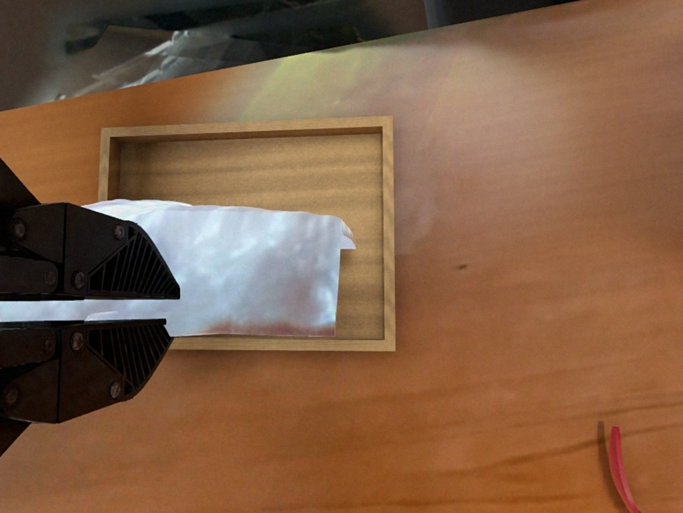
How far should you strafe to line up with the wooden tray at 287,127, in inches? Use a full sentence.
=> The left-right offset of the wooden tray at 287,127 with respect to the end effector is 0.6 inches right.
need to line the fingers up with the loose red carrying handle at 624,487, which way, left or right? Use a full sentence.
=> The loose red carrying handle at 624,487 is positioned to the gripper's right.
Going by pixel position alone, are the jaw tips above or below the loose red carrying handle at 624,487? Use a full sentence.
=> In the photo, the jaw tips are above the loose red carrying handle at 624,487.
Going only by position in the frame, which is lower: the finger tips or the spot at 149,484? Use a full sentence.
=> The spot at 149,484 is lower in the frame.
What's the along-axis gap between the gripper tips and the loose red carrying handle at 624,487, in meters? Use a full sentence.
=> Along the tool axis, the loose red carrying handle at 624,487 sits beyond the tool tip by 0.171 meters.
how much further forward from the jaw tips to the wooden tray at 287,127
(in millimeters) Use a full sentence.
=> In the pointing direction, the distance still to close between the jaws and the wooden tray at 287,127 is 180 millimeters.
